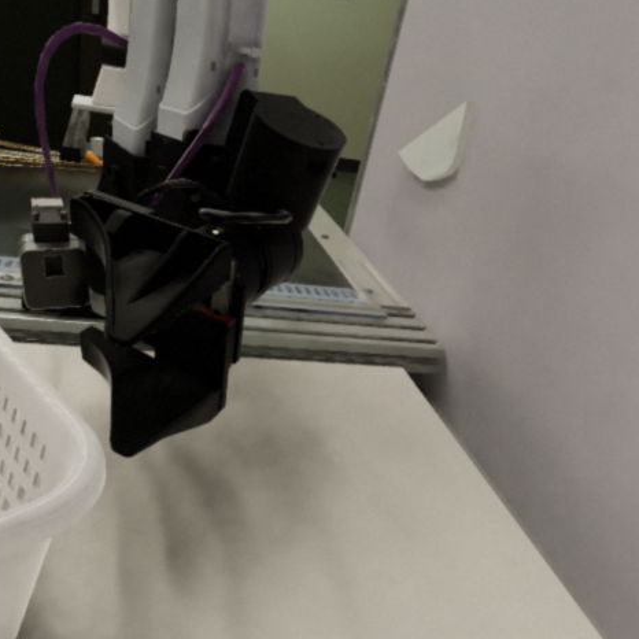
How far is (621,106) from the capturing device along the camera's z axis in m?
0.51

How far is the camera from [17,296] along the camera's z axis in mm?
592

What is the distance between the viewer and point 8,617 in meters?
0.24

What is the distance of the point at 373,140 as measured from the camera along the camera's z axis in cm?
93.0

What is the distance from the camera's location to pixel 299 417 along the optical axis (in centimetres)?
50.5

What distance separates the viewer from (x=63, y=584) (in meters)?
0.31
